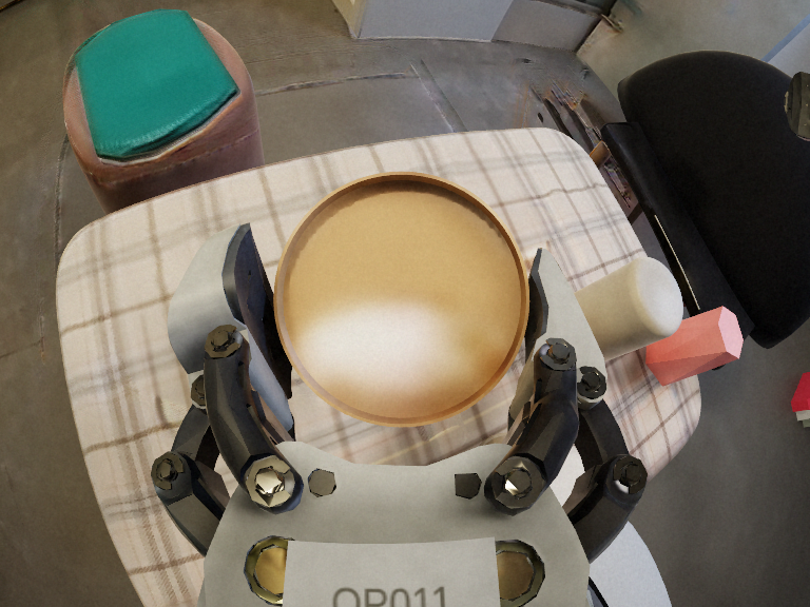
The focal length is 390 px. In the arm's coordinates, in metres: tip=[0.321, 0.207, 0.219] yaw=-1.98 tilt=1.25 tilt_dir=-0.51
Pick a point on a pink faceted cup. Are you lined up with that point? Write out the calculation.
Pink faceted cup: at (686, 354)
Going straight down, the gripper lands at: (341, 352)
Offset right in the picture ≈ 0.326 m
Offset up in the picture ≈ -0.003 m
Picture right, in the arm's axes = (cos(yaw), sin(yaw)) = (cos(-1.98), sin(-1.98)) = (-0.398, -0.917)
Picture up, in the arm's axes = (-sin(yaw), cos(yaw)) = (0.917, -0.398)
Move = offset right · picture right + offset up · picture up = 0.326 · (-0.398, -0.917) + (-0.003) · (0.917, -0.398) = (-0.132, -0.298) m
Goal = tip + move = (0.321, 0.207) + (-0.132, -0.298) = (0.189, -0.091) m
Distance to move = √((-0.132)² + (-0.298)²) = 0.326 m
Lined up (within 0.02 m)? 0.326 ≥ 0.02, so no
